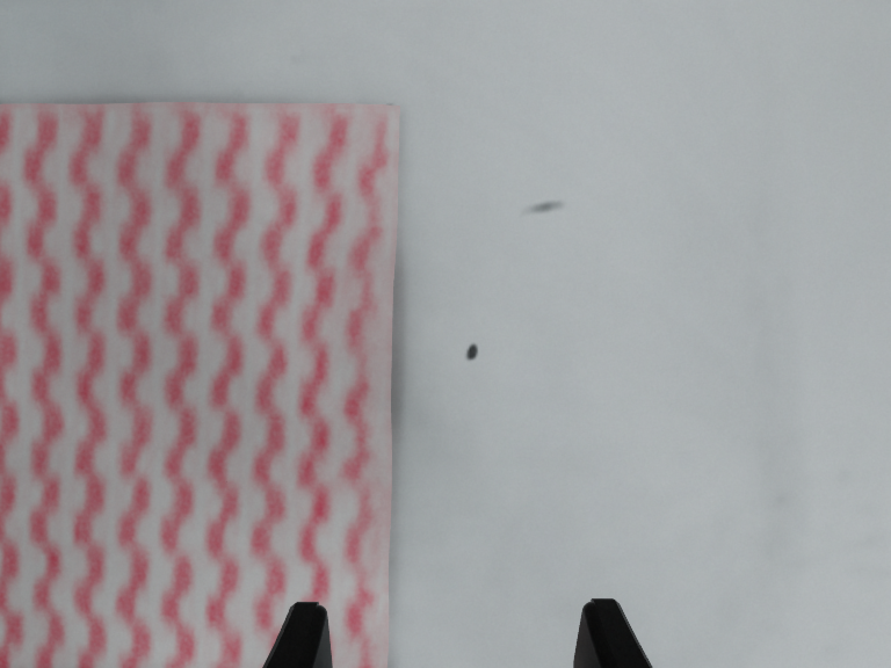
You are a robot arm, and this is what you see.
<question>Determine the lateral and vertical displacement of the end effector required to align it with pixel (688, 150) in the end effector's frame.</question>
<answer>Roughly 72 mm right and 63 mm up.</answer>
<question>What's the gripper-frame vertical offset between the gripper's line and pixel (138, 104)?</question>
<answer>Approximately 74 mm up.</answer>
<question>Can you tell me the distance from the gripper's fingers to pixel (172, 550)?</question>
<answer>The gap is 124 mm.</answer>
<question>Along the gripper's forward direction, how far do the fingertips have left to pixel (688, 150)?</question>
<answer>117 mm ahead.</answer>
<question>How far laterally do the gripper fingers have to travel to be aligned with pixel (138, 104)?</question>
<answer>I'd say 101 mm left.</answer>
